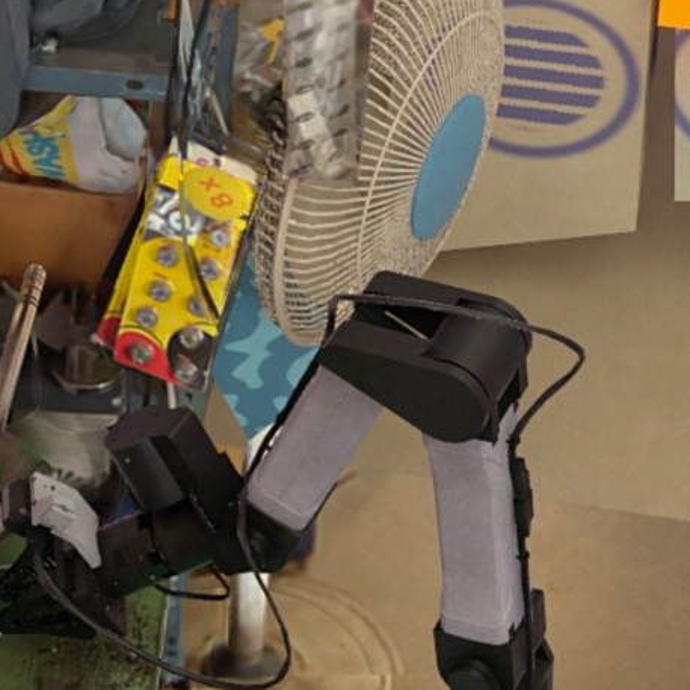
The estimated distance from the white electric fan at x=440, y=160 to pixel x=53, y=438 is 1.8 ft.
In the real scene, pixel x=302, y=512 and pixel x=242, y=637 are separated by 3.8 ft, point to point.
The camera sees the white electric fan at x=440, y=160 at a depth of 9.1 ft.
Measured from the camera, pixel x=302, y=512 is 7.3 ft away.
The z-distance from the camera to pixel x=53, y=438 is 10.1 ft.
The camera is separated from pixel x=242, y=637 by 11.0 ft.
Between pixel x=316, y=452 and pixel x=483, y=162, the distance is 5.3 ft.
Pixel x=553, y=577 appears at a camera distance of 11.7 ft.
